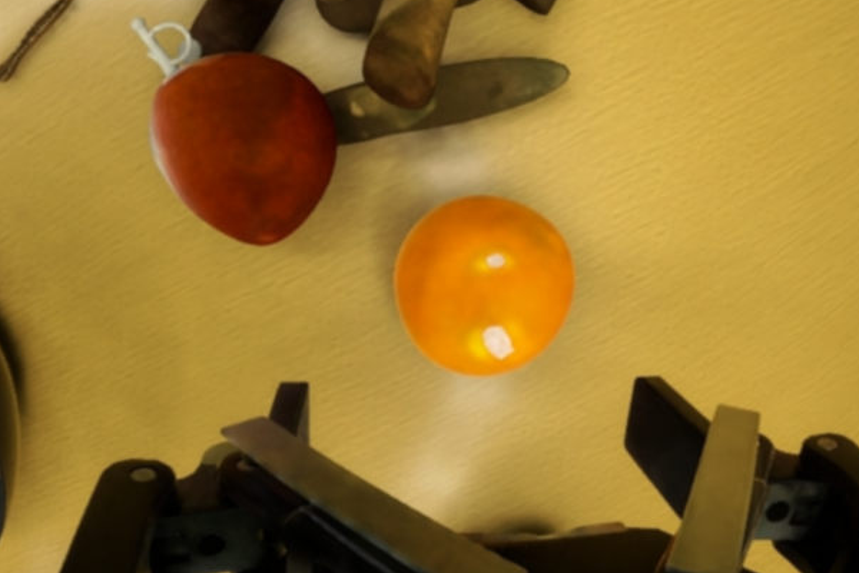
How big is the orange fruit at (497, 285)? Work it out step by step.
Real size ≈ 7.4 cm
Opposite edges: (393, 285), (575, 285)
Size in pixels = 575 - 393 = 182 px
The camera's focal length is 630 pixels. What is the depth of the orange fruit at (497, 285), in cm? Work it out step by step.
Distance = focal length * real size / size in pixels = 630 * 7.4 / 182 = 25.6 cm
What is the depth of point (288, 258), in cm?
28.8
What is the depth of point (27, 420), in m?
0.304
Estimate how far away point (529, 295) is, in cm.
23.1
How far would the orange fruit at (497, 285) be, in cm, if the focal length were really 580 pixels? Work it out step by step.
Distance = focal length * real size / size in pixels = 580 * 7.4 / 182 = 23.6 cm
